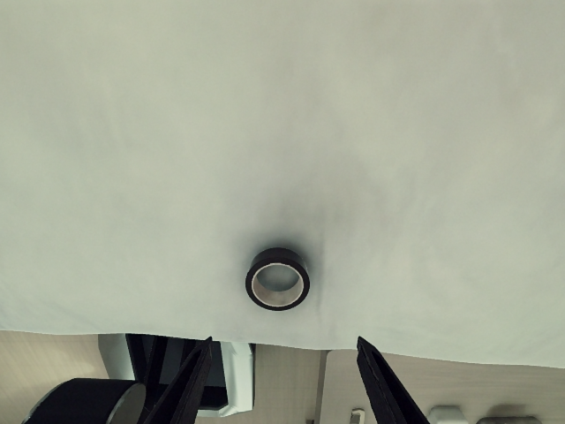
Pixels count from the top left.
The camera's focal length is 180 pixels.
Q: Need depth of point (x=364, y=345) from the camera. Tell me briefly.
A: In this image, the depth of point (x=364, y=345) is roughly 3.6 inches.
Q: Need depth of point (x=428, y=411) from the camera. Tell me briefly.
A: In this image, the depth of point (x=428, y=411) is roughly 12.5 inches.
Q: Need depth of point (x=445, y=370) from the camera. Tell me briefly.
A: In this image, the depth of point (x=445, y=370) is roughly 11.2 inches.
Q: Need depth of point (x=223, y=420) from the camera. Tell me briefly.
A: In this image, the depth of point (x=223, y=420) is roughly 45.2 inches.
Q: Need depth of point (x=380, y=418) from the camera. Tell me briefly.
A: In this image, the depth of point (x=380, y=418) is roughly 2.8 inches.
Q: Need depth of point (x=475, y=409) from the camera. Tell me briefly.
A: In this image, the depth of point (x=475, y=409) is roughly 12.4 inches.
